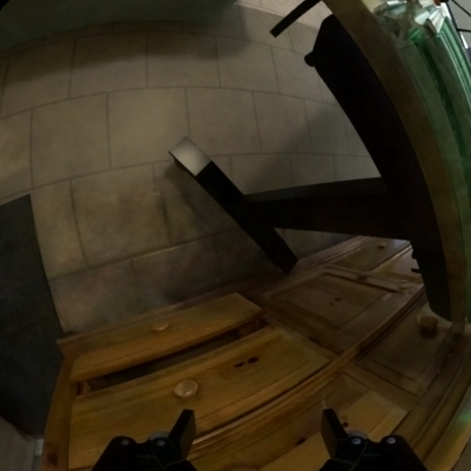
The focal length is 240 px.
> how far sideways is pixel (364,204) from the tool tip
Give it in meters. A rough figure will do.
right by 0.16
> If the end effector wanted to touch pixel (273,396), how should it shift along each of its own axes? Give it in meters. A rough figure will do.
right by 0.03, then down by 0.12, then forward by 0.24
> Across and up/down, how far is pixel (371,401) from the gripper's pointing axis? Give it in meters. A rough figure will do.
right by 0.18, then down by 0.11
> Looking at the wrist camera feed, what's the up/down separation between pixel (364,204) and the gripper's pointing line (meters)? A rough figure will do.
up by 0.20
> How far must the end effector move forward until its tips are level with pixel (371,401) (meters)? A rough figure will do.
0.18
